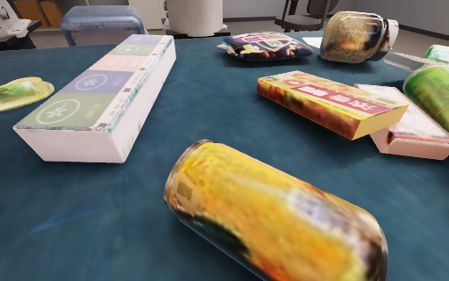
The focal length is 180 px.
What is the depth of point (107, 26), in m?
0.508
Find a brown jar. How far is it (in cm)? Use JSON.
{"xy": [356, 44], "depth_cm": 34.4}
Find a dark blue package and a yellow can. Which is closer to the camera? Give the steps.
Dark blue package: at (274, 44), depth ≈ 36.1 cm
Yellow can: at (304, 230), depth ≈ 8.2 cm
Comparison: 8.2 < 36.1
Closer to the camera: yellow can
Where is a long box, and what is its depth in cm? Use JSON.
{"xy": [130, 76], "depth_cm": 21.8}
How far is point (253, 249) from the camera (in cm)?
8.7
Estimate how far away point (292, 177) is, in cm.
10.6
